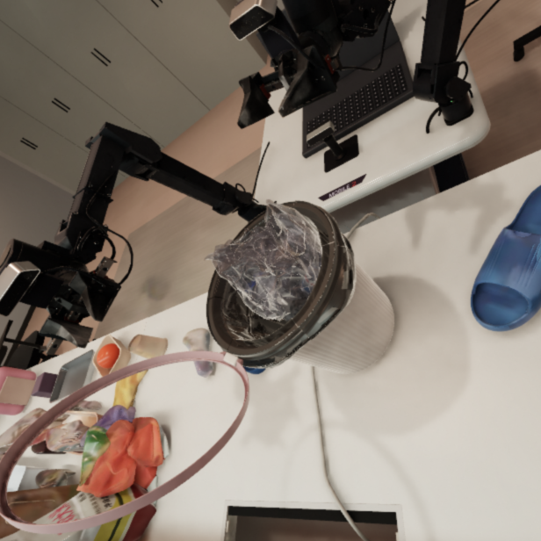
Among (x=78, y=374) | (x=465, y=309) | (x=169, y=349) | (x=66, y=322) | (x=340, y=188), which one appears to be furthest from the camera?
(x=78, y=374)

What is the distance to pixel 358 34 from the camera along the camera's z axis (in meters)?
0.507

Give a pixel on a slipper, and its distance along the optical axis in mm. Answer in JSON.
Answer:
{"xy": [537, 259], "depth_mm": 399}

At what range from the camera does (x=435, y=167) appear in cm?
142.4

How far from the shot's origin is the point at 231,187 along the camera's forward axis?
3.214ft

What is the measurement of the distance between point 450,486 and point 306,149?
0.912 meters

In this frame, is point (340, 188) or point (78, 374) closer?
point (340, 188)

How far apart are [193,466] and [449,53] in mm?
776

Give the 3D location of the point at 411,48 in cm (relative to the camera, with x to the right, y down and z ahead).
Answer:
(41.9, -62.8, 91.8)

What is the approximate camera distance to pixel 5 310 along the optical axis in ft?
1.669

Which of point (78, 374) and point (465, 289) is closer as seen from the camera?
point (465, 289)

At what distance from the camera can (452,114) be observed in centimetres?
67.4

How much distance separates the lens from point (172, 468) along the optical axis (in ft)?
2.747

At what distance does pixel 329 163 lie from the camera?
3.068 feet

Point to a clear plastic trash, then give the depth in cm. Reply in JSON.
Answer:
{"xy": [277, 276], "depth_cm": 42.3}

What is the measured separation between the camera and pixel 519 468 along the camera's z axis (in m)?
0.369

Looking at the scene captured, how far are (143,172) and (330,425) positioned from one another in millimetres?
687

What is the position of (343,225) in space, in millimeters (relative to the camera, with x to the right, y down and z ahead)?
(281, -156, 1144)

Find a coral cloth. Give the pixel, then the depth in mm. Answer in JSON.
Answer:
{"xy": [131, 450], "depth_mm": 863}

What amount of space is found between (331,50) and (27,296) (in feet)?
1.848
